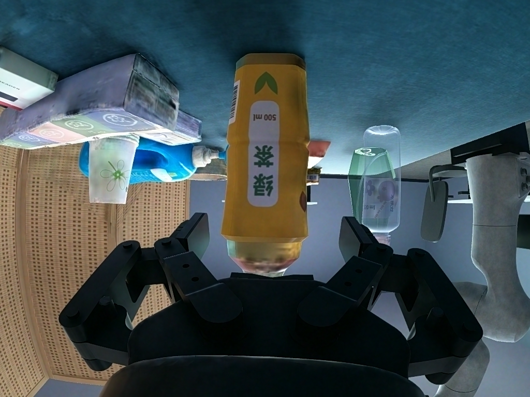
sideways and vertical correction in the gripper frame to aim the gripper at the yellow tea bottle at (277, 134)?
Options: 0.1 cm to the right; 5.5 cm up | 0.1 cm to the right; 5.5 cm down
0.1 cm to the right; 5.5 cm up

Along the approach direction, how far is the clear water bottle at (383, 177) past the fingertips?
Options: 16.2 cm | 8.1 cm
16.2 cm

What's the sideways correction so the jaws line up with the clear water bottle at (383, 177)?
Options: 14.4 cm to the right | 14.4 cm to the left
14.4 cm to the right

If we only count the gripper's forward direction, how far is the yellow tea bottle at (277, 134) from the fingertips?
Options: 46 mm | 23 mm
23 mm

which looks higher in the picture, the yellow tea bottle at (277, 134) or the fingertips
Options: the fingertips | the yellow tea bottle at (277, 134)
the yellow tea bottle at (277, 134)

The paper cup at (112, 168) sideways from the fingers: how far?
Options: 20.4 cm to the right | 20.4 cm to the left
20.4 cm to the left

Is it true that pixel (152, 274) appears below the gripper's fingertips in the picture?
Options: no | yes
yes

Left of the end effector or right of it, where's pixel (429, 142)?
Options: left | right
right

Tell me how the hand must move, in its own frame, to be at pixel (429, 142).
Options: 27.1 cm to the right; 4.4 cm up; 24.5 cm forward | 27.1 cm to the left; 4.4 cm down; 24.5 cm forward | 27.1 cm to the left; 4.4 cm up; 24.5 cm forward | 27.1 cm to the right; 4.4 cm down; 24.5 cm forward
27.1 cm to the right; 4.4 cm up; 24.5 cm forward

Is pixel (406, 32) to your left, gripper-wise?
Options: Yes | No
No

